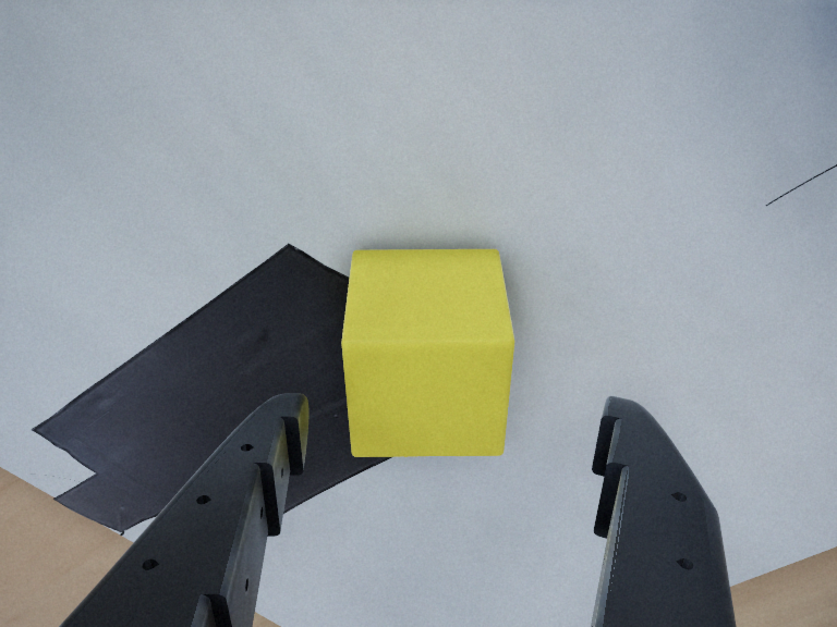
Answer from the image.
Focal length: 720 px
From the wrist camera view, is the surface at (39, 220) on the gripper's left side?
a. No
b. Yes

b

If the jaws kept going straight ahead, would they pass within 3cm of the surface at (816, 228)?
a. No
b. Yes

a

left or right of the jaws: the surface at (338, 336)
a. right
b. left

b

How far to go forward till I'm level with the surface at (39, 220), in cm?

2.2cm.

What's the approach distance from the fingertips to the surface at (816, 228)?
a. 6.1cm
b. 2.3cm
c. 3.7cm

b

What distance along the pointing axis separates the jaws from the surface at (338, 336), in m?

0.023m.

